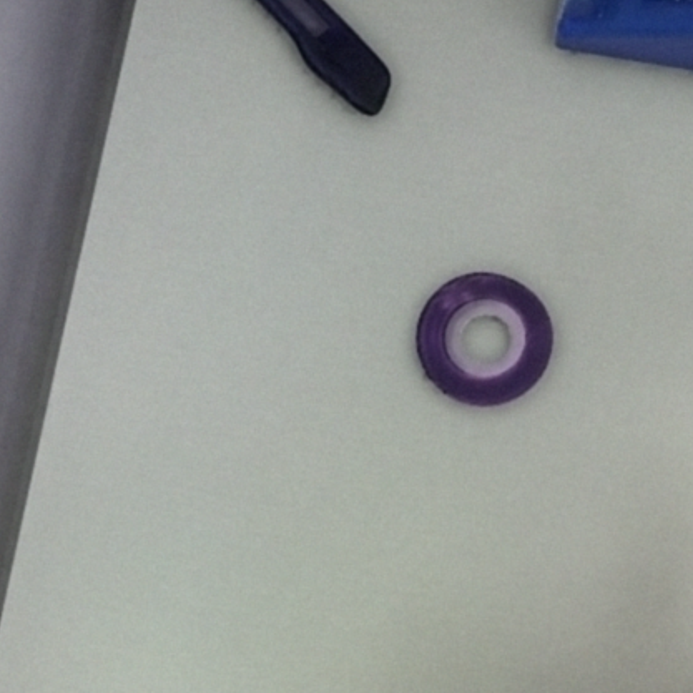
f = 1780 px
How wide is the purple tape roll from the gripper's point of view, in m? Format: JSON
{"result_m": 0.070}
